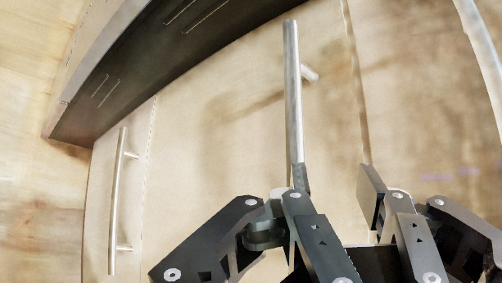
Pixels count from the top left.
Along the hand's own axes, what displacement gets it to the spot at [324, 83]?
Right by 0.4 cm / up by 4.5 cm / forward by 7.4 cm.
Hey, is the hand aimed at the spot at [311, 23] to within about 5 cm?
No.
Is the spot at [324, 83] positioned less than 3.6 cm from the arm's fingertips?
No.
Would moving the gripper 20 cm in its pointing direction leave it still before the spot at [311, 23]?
No.
